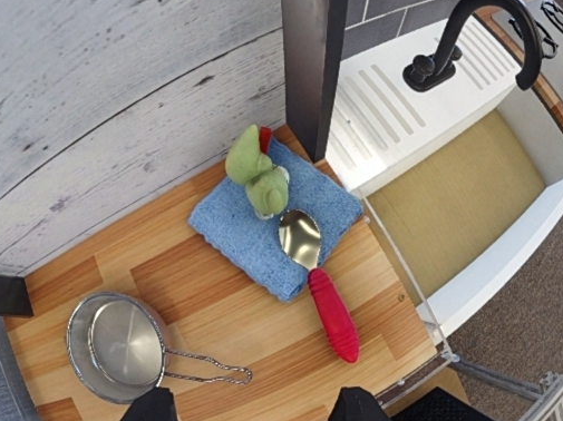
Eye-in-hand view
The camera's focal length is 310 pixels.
Input: Where is the green plush toy @ (x=245, y=162) left-right relative to the gripper fingers, and how far?
Output: left: 3 millimeters
Input: If I want the fingers aimed exactly at the spoon @ (x=307, y=232), how do I shift them without going forward?
Output: right: 45 millimeters, up: 6 millimeters
Input: Tool tip moves 56 millimeters along its heading. Still short of the green plush toy @ (x=245, y=162) afterwards? Write 1 for yes and 0 for no.
Output: 1
Input: Tell me the distance between the camera and the surface at (x=49, y=340).
Output: about 242 millimeters
Input: In gripper-forward terms, how far away is the spoon @ (x=307, y=232) from the tips?
Output: about 151 millimeters
Input: How much farther forward along the gripper's axis is the surface at (x=41, y=339) than the fingertips?
Output: about 129 millimeters
